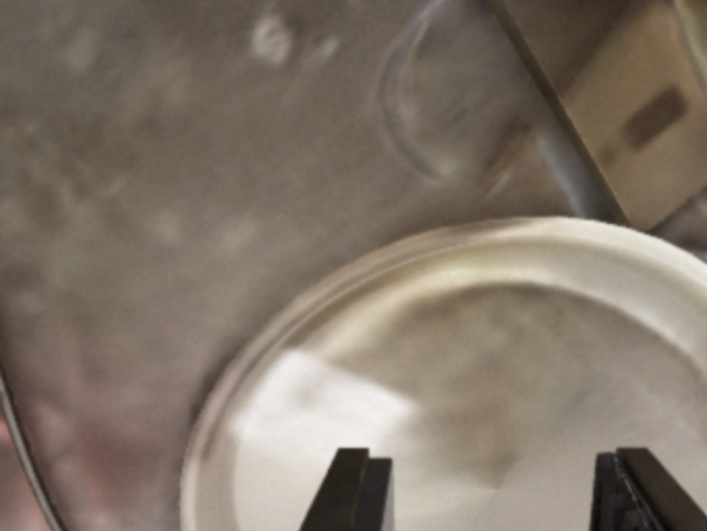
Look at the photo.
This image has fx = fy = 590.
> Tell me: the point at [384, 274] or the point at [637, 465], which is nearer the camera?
point at [637, 465]
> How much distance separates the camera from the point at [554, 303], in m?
0.216
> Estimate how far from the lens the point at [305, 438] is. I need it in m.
0.230
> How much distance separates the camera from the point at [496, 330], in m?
0.218
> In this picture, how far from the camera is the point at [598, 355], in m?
0.225
